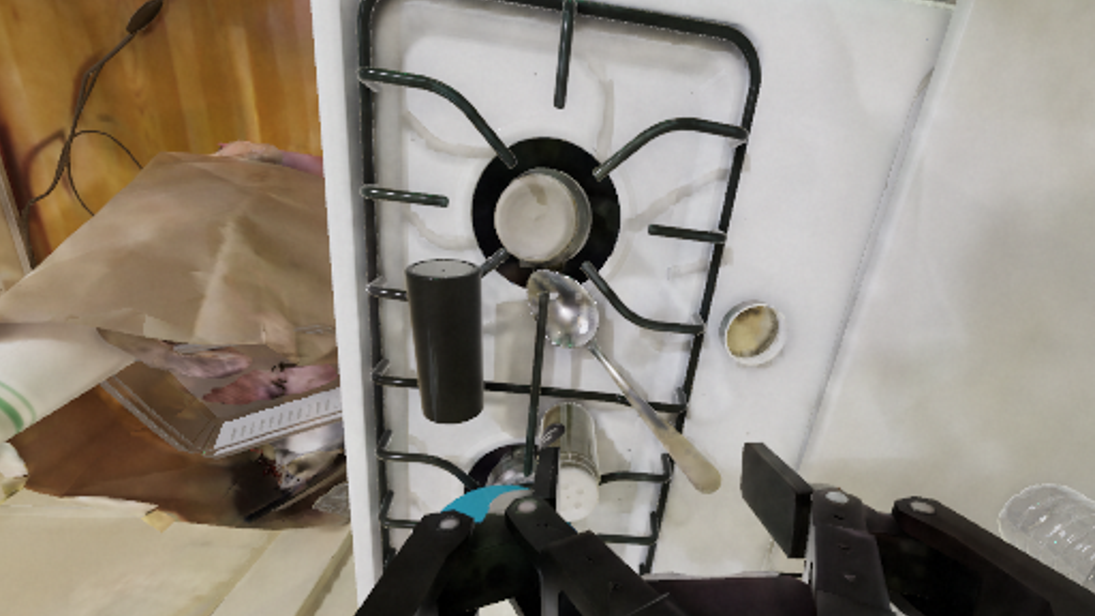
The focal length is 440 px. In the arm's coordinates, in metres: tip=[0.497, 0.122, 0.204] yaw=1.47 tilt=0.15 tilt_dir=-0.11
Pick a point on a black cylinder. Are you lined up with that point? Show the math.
Black cylinder: at (452, 298)
Spot straight below the gripper: (606, 327)
Error right in the image ≈ -0.089 m
Error up in the image ≈ 0.045 m
Image right, in the arm's axes = (cos(yaw), sin(yaw)) = (cos(1.47), sin(1.47)) = (0.101, 0.995)
Image up, in the arm's axes = (-sin(yaw), cos(yaw)) = (-0.995, 0.101)
Move = error right × image right + error up × image up = -0.089 × (0.101, 0.995) + 0.045 × (-0.995, 0.101) = (-0.054, -0.084) m
Goal = tip + move = (0.497, 0.122) + (-0.054, -0.084) = (0.443, 0.038) m
Distance to move = √((-0.054)² + (-0.084)²) = 0.100 m
Lined up (within 0.02 m)? 0.100 ≥ 0.02, so no
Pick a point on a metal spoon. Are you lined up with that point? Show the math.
Metal spoon: at (569, 317)
Spot straight below the gripper: (606, 327)
Error right in the image ≈ -0.028 m
Error up in the image ≈ 0.011 m
Image right, in the arm's axes = (cos(yaw), sin(yaw)) = (cos(1.47), sin(1.47)) = (0.101, 0.995)
Image up, in the arm's axes = (-sin(yaw), cos(yaw)) = (-0.995, 0.101)
Move = error right × image right + error up × image up = -0.028 × (0.101, 0.995) + 0.011 × (-0.995, 0.101) = (-0.014, -0.027) m
Goal = tip + move = (0.497, 0.122) + (-0.014, -0.027) = (0.483, 0.095) m
Distance to move = √((-0.014)² + (-0.027)²) = 0.030 m
Lined up (within 0.02 m)? 0.030 ≥ 0.02, so no
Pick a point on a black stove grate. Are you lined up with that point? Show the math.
Black stove grate: at (465, 105)
Spot straight below the gripper: (606, 327)
Error right in the image ≈ -0.082 m
Error up in the image ≈ 0.139 m
Image right, in the arm's axes = (cos(yaw), sin(yaw)) = (cos(1.47), sin(1.47)) = (0.101, 0.995)
Image up, in the arm's axes = (-sin(yaw), cos(yaw)) = (-0.995, 0.101)
Move = error right × image right + error up × image up = -0.082 × (0.101, 0.995) + 0.139 × (-0.995, 0.101) = (-0.147, -0.068) m
Goal = tip + move = (0.497, 0.122) + (-0.147, -0.068) = (0.350, 0.054) m
Distance to move = √((-0.147)² + (-0.068)²) = 0.162 m
Lined up (within 0.02 m)? 0.162 ≥ 0.02, so no
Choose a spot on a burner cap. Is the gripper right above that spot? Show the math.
Burner cap: at (527, 217)
Spot straight below the gripper: (606, 327)
Error right in the image ≈ -0.055 m
Error up in the image ≈ 0.081 m
Image right, in the arm's axes = (cos(yaw), sin(yaw)) = (cos(1.47), sin(1.47)) = (0.101, 0.995)
Image up, in the arm's axes = (-sin(yaw), cos(yaw)) = (-0.995, 0.101)
Move = error right × image right + error up × image up = -0.055 × (0.101, 0.995) + 0.081 × (-0.995, 0.101) = (-0.086, -0.047) m
Goal = tip + move = (0.497, 0.122) + (-0.086, -0.047) = (0.411, 0.075) m
Distance to move = √((-0.086)² + (-0.047)²) = 0.098 m
Lined up (within 0.02 m)? 0.098 ≥ 0.02, so no
